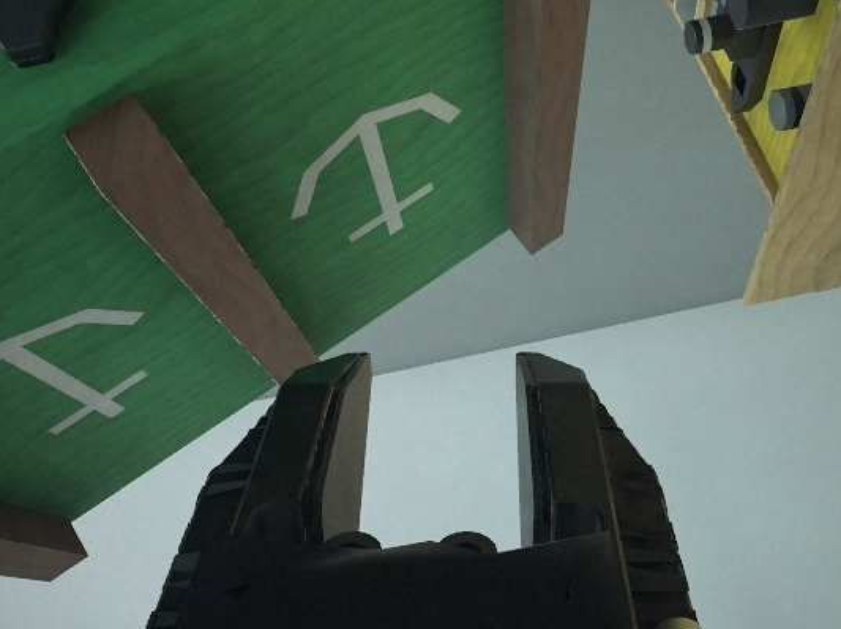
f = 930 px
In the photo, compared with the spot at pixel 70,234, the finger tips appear lower.
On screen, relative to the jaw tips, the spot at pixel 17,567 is lower.
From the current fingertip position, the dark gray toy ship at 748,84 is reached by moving 9.1 centimeters right, 0.7 centimeters up and 15.3 centimeters forward.
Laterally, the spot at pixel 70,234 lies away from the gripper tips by 6.3 centimeters left.
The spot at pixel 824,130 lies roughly 11.5 centimeters from the fingertips.
